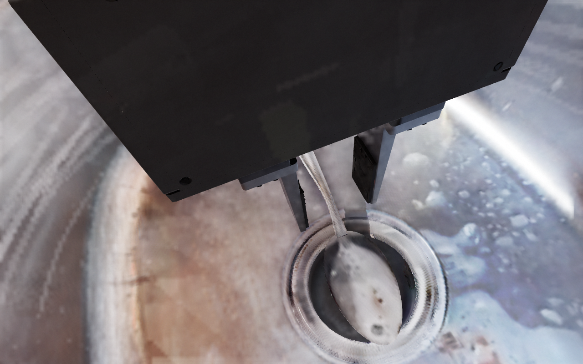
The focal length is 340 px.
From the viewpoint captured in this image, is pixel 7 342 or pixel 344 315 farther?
pixel 344 315

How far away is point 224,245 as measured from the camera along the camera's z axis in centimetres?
24.2

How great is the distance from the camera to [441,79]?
13.7 centimetres

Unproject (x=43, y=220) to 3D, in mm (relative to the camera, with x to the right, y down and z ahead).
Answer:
(-142, 22, 196)

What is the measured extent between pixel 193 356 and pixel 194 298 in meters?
0.034

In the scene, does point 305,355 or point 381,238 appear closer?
point 305,355

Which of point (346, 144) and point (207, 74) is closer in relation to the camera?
point (207, 74)

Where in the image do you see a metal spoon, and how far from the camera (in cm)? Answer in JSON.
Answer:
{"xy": [367, 277], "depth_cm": 22.6}

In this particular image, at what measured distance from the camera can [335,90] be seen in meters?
0.120

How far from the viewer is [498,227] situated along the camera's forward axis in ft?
0.737

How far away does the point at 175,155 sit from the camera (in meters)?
0.117

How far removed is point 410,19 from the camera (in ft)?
0.355

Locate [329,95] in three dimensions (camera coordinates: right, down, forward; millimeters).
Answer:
(14, -31, 121)

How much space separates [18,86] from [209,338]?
182 millimetres

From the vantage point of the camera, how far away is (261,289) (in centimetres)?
22.3

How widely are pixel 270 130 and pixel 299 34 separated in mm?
37

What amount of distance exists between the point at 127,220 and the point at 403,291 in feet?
0.682

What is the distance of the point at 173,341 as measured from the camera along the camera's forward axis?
0.208 metres
